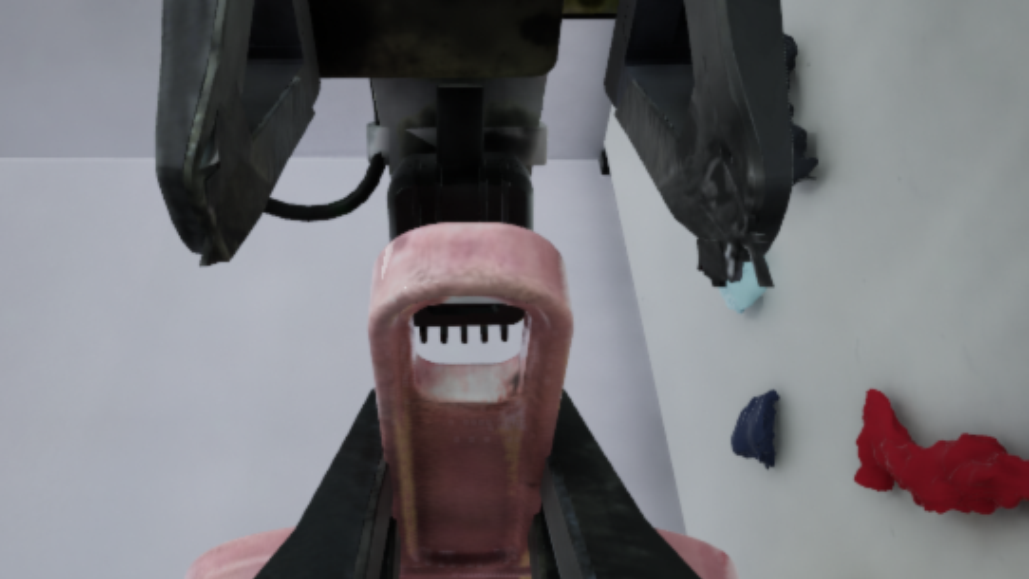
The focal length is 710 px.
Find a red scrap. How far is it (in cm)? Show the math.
Location: (986, 475)
Edge pixels: (934, 510), (965, 433)
Span in pixels = sqrt((965 - 934)^2 + (510 - 433)^2) = 83 px
Real span ≈ 3.0 cm
Depth = focal length * real span / span in pixels = 710 * 3.0 / 83 = 25.7 cm
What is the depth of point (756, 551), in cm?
45.4
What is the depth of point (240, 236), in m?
0.086
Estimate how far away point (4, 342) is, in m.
0.773
